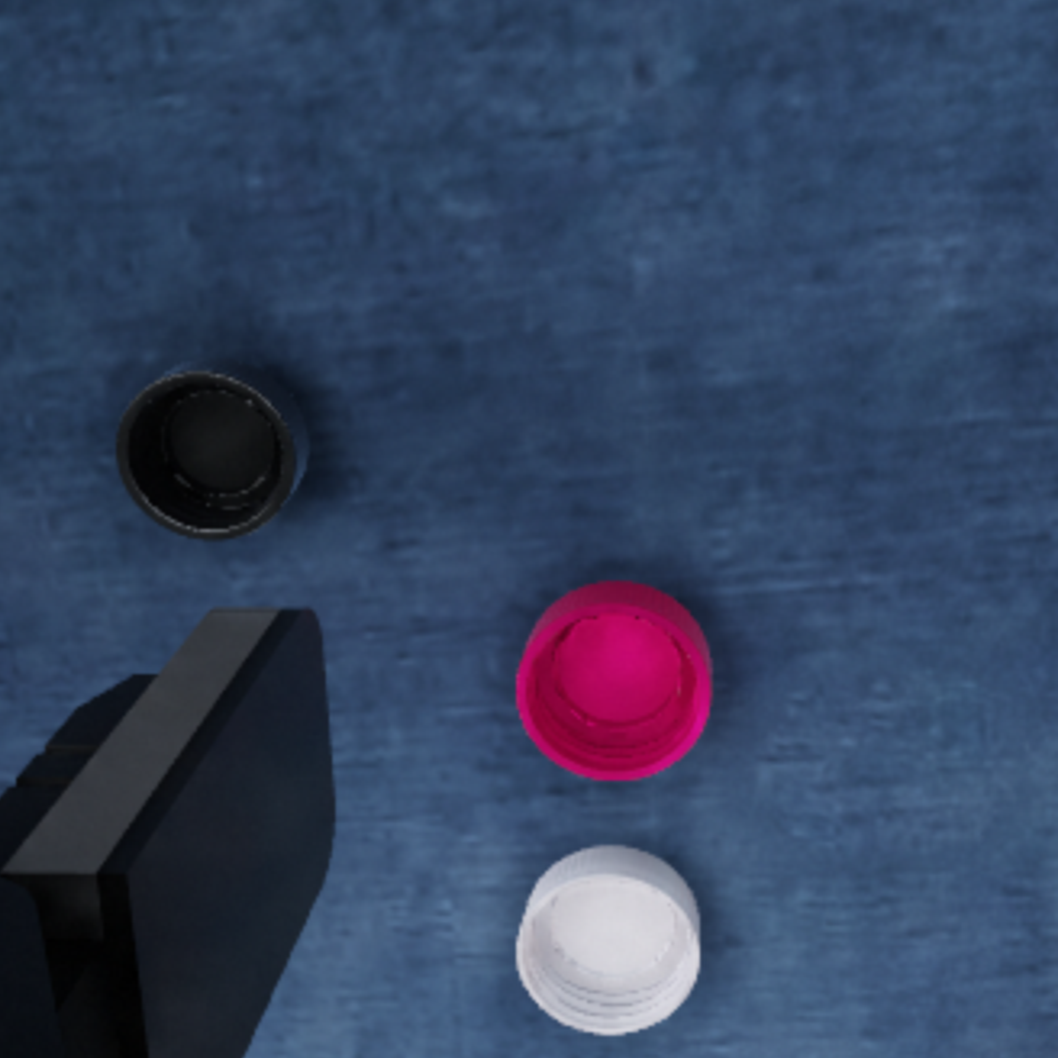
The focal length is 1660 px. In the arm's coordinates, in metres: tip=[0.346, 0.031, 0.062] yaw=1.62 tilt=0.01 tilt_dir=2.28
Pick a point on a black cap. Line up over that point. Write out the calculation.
Black cap: pixel (198, 462)
Where the gripper would land: (747, 280)
Offset right in the picture ≈ -0.093 m
Offset up in the picture ≈ -0.031 m
Picture right, in the arm's axes = (cos(yaw), sin(yaw)) = (cos(1.62), sin(1.62)) = (-0.049, 0.999)
Picture up, in the arm's axes = (-sin(yaw), cos(yaw)) = (-0.999, -0.049)
Move = offset right × picture right + offset up × picture up = -0.093 × (-0.049, 0.999) + (-0.031) × (-0.999, -0.049) = (0.036, -0.091) m
Target = tip + move = (0.346, 0.031) + (0.036, -0.091) = (0.382, -0.060) m
Distance to move = √(0.036² + (-0.091)²) = 0.098 m
Lined up before moving (within 0.02 m)? 0.098 ≥ 0.02, so no
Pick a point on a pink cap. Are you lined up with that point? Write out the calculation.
Pink cap: pixel (575, 704)
Where the gripper would land: (747, 280)
Offset right in the picture ≈ -0.030 m
Offset up in the picture ≈ -0.077 m
Picture right, in the arm's axes = (cos(yaw), sin(yaw)) = (cos(1.62), sin(1.62)) = (-0.049, 0.999)
Picture up, in the arm's axes = (-sin(yaw), cos(yaw)) = (-0.999, -0.049)
Move = offset right × picture right + offset up × picture up = -0.030 × (-0.049, 0.999) + (-0.077) × (-0.999, -0.049) = (0.078, -0.026) m
Target = tip + move = (0.346, 0.031) + (0.078, -0.026) = (0.424, 0.005) m
Distance to move = √(0.078² + (-0.026)²) = 0.082 m
Lined up (within 0.02 m)? 0.082 ≥ 0.02, so no
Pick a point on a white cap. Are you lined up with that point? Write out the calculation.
White cap: pixel (611, 940)
Where the gripper would land: (747, 280)
Offset right in the picture ≈ -0.025 m
Offset up in the picture ≈ -0.124 m
Picture right, in the arm's axes = (cos(yaw), sin(yaw)) = (cos(1.62), sin(1.62)) = (-0.049, 0.999)
Picture up, in the arm's axes = (-sin(yaw), cos(yaw)) = (-0.999, -0.049)
Move = offset right × picture right + offset up × picture up = -0.025 × (-0.049, 0.999) + (-0.124) × (-0.999, -0.049) = (0.125, -0.019) m
Target = tip + move = (0.346, 0.031) + (0.125, -0.019) = (0.471, 0.012) m
Distance to move = √(0.125² + (-0.019)²) = 0.126 m
Lined up (within 0.02 m)? 0.126 ≥ 0.02, so no
